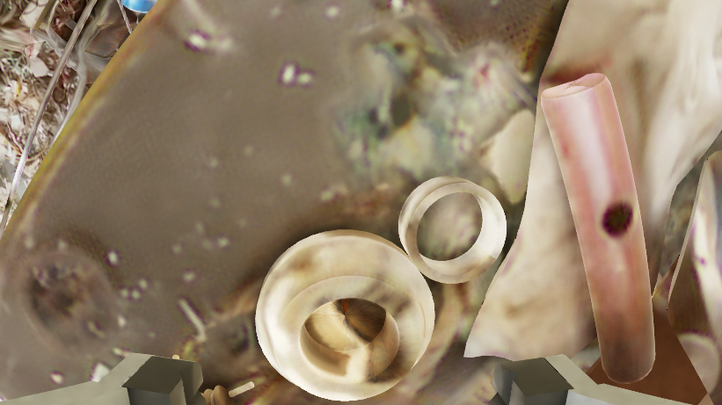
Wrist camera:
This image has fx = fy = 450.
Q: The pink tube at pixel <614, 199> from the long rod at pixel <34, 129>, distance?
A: About 59.5 cm.
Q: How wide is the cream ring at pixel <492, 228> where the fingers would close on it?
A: About 3.1 cm.
